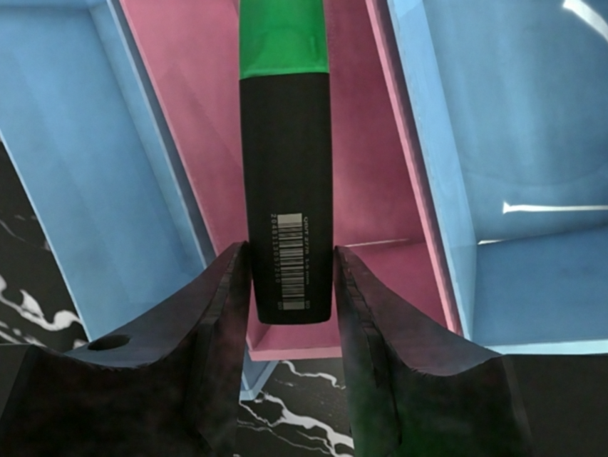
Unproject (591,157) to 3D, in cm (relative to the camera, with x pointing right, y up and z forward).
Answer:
(10.8, 2.7, 18.5)

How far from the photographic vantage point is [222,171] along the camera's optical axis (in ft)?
0.58

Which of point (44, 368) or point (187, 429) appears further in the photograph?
point (187, 429)

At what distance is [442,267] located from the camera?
14.8 centimetres

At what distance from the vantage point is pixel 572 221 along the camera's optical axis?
197 millimetres

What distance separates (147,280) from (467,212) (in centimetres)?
15.3

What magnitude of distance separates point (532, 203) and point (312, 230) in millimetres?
107

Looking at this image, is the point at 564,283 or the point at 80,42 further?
the point at 80,42

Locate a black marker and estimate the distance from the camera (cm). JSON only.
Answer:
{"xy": [290, 158], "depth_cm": 14.0}

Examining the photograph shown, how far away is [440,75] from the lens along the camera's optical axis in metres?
0.19

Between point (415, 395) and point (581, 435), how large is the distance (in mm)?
32

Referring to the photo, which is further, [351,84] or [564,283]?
[351,84]

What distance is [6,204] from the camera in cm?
29.9

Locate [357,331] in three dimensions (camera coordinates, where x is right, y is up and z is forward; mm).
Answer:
(11, -21, 98)

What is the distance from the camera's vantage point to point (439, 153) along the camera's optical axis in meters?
0.15

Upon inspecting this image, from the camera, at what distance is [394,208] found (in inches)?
8.53

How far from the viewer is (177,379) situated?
7.4 cm

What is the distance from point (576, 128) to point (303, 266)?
0.12 meters
